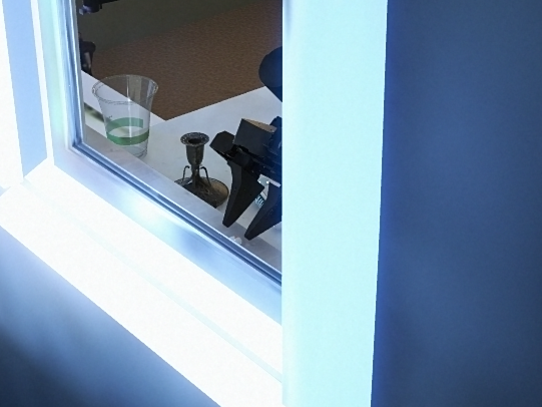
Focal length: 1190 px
### Which one is more in the foreground, the spot at pixel x=44, y=376 or the spot at pixel x=411, y=398?
The closer one is the spot at pixel x=411, y=398.

### the spot at pixel x=424, y=301 further than 500mm from cam
Return a boolean.
True

### Distance of the spot at pixel x=379, y=305 from the lens?
Roughly 1063mm from the viewpoint.

